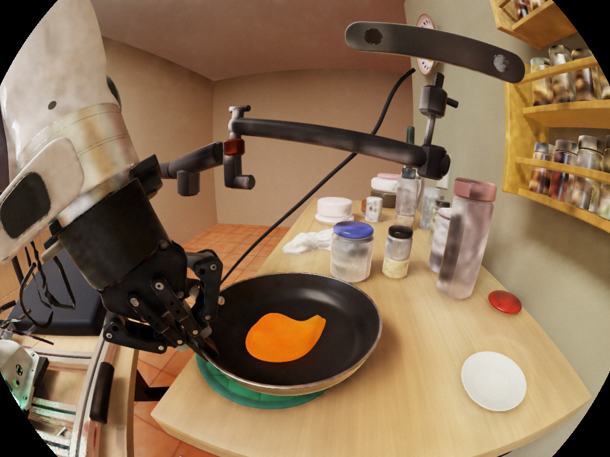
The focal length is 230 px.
Next: the spice jar located at 398,257 or the bottle located at 405,198, which is closer to the camera? -> The spice jar is in front.
How far does pixel 303,380 lie from the point of view of this shot? -> Pixel 303,380 sits about 187 mm away.
Find the depth of the tub located at 357,237. -> 389 mm.
From where this photo was taken, how far away is the orange blob located at 295,342? -> About 222 mm.
What is the depth value of the tall container located at 469,204? -> Looks like 296 mm.
